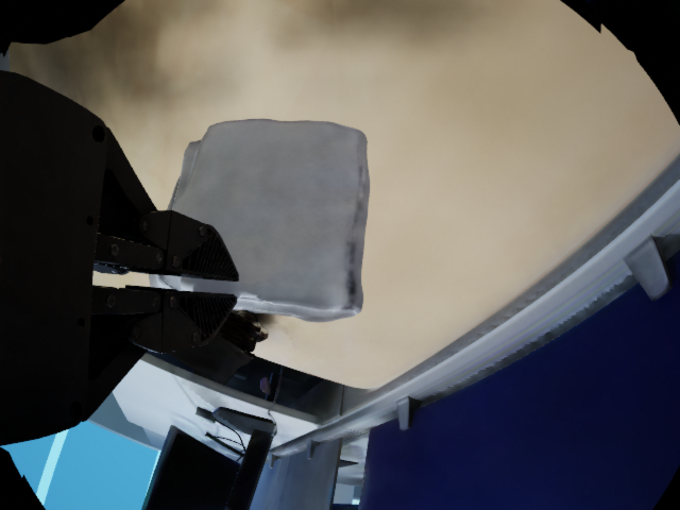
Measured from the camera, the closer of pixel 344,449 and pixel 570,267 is pixel 570,267.
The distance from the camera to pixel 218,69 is 13.1 inches.
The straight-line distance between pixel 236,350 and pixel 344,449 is 35.6 inches.
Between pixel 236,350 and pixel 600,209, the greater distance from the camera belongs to pixel 236,350.
